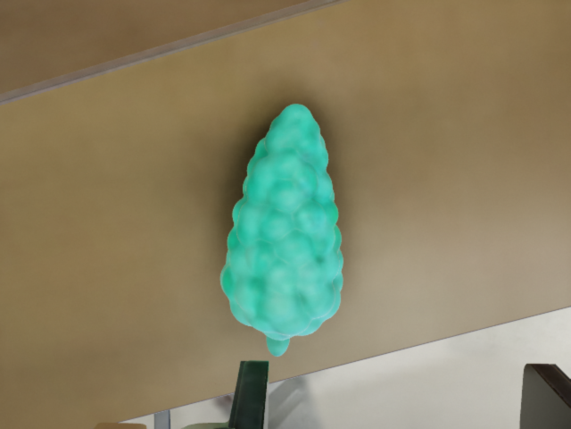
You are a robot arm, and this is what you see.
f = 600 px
Prompt: What's the horizontal offset of the teal toy grapes from the tool tip in this view (centimetres)? Tell me briefly.
Response: Estimate: 2.6 centimeters to the left.

Prompt: Is the target, the point at x=320, y=164, left or right of where the fingers are? Tell me briefly.
Response: Easy: left.

Prompt: The gripper needs to line up with the point at x=133, y=327; what side-to-side move does that take (centimetres)? Tell me briefly.
Response: Roughly 9.1 centimeters to the left.

Prompt: Q: in the end effector's frame, how should the end effector translate to align with the point at x=177, y=245 (centimetres)? Answer in a sentence.
Response: It needs 7.0 centimeters to the left and 2.2 centimeters up.

Prompt: Does the TCP fall short of the teal toy grapes after 7 centimeters along its heading? Reply YES or NO.
Response: NO

Prompt: Compute the distance along the gripper's forward axis from the finger tips to the point at x=177, y=245. I need it in centimetres. Tell me briefly.
Response: About 7.1 centimeters, forward only.

